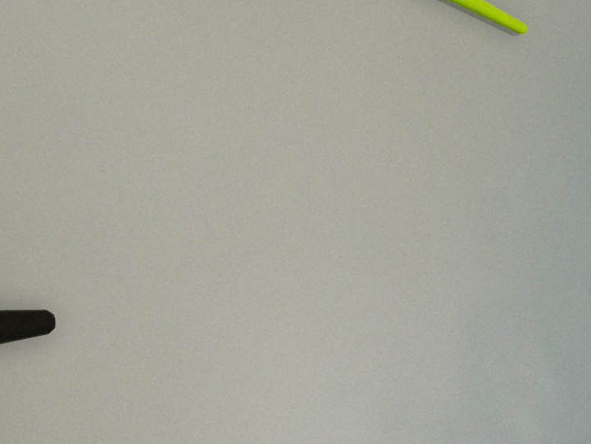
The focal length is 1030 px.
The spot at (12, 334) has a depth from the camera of 20.5 cm.
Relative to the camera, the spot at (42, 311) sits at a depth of 21.0 cm.
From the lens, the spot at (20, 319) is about 20.6 cm away.
